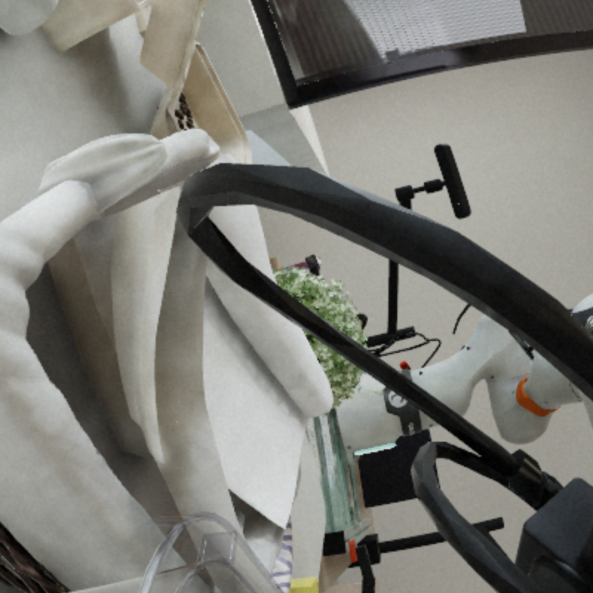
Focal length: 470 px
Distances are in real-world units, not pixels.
Input: Judging from the image, how far is the spot at 65,515 from the spot at 303,196?
Output: Straight line: 7.7 centimetres.
Input: I'm trying to tell which is farther from the camera, the spot at 261,470 or the spot at 45,89.
Output: The more distant is the spot at 45,89.
Input: Of the spot at 98,12 and the spot at 65,515, which sits deeper in the scene?
Output: My answer is the spot at 98,12.
Input: What's the camera's distance to the spot at 28,3?
Output: Estimated at 17.7 centimetres.
Input: How far away from the viewer does the spot at 303,196 sit?
Output: Close to 4.7 centimetres.
Input: At what distance from the camera does the spot at 67,150 appear?
Output: Around 24.4 centimetres.
